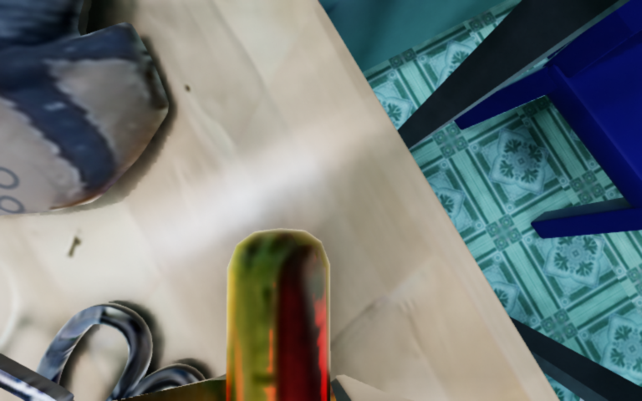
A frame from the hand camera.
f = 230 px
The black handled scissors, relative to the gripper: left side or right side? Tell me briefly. My answer: left.
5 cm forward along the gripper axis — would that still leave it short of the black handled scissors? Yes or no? no
